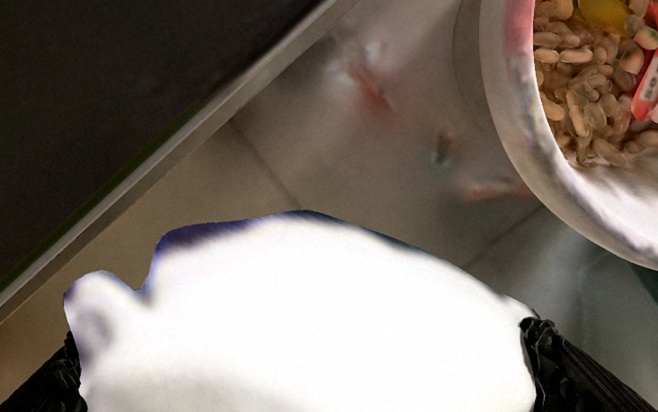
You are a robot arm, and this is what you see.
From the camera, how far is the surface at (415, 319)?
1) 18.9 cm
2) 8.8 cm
2)

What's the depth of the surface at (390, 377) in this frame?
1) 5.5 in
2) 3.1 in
2)

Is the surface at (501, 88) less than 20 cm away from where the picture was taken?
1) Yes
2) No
2)

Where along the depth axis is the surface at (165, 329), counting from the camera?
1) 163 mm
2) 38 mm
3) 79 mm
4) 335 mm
3)

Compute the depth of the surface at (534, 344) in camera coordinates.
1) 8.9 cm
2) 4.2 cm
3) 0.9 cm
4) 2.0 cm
1)

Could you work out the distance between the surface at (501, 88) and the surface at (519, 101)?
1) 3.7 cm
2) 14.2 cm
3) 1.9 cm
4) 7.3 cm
3)

